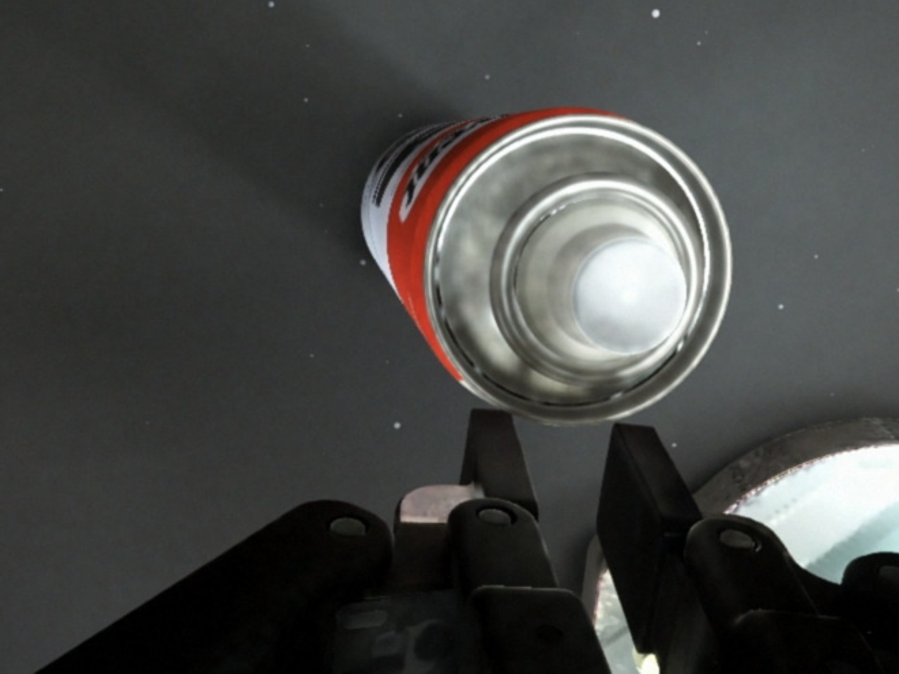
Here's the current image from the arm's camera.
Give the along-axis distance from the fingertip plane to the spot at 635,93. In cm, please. 13.6 centimeters
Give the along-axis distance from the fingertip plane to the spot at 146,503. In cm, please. 13.7 centimeters
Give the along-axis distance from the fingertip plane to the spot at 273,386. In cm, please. 13.6 centimeters
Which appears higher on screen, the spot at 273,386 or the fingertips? the spot at 273,386
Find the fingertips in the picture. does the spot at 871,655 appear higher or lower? lower
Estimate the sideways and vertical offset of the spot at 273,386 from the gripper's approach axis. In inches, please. 2.7 inches left and 1.5 inches down
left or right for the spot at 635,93 right
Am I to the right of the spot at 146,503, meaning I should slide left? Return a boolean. true
